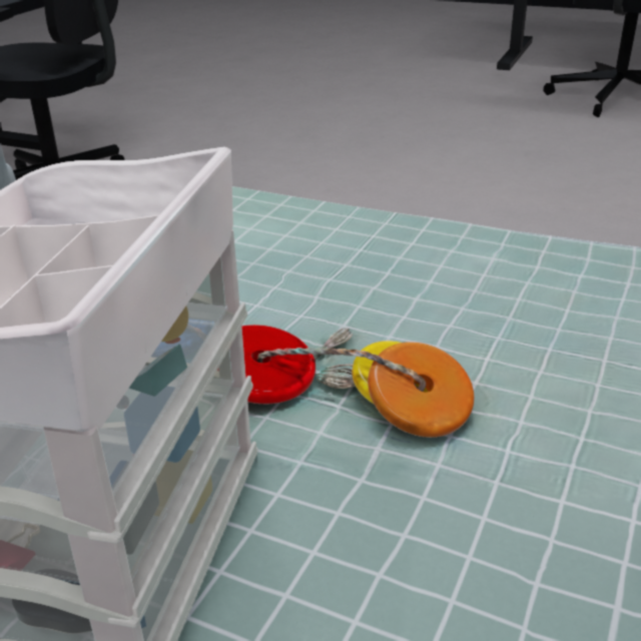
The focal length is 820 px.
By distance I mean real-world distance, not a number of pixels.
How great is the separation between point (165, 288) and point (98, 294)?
0.075m

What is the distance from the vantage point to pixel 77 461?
36.4cm

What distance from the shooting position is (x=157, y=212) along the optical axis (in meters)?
0.524

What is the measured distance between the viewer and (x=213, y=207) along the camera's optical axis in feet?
1.568

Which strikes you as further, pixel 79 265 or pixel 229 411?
pixel 229 411

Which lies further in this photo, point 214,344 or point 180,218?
point 214,344

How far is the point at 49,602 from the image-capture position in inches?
16.63

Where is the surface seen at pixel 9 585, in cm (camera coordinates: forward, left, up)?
(42.2, 16.1, -13.7)

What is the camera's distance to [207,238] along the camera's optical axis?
0.476 metres

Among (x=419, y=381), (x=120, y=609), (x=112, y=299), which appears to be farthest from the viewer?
(x=419, y=381)

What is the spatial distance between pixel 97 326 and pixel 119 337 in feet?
0.084

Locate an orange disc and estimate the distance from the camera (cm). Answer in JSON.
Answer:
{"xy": [448, 402], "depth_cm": 64.5}

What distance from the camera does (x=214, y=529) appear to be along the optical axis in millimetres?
542

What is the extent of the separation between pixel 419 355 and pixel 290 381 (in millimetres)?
108

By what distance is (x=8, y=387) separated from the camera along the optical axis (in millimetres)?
345

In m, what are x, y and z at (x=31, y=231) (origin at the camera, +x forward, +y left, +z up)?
(0.454, 0.160, 0.049)

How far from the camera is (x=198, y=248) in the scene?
1.516ft

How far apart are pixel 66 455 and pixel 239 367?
22.1cm
